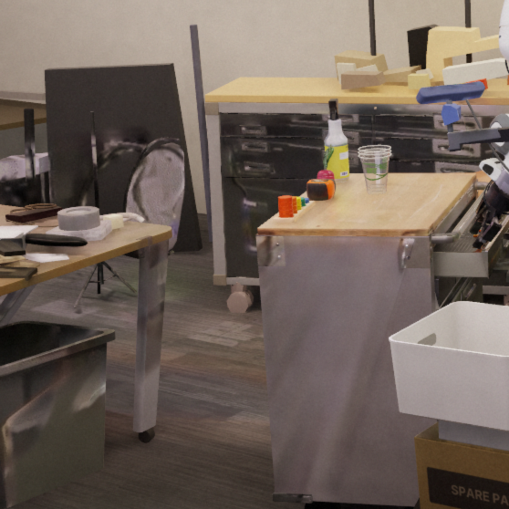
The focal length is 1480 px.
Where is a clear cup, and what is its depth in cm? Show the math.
Location: (373, 173)
Edge pixels: (375, 157), (378, 194)
Size in pixels = √((378 − 375)² + (194 − 157)²) = 37 px
Actual size ≈ 10.6 cm
Depth = focal length × actual size ÷ size in pixels = 1480 × 10.6 ÷ 37 = 424.0 cm
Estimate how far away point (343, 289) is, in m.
3.802
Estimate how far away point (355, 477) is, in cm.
393.2
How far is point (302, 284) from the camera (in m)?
3.827
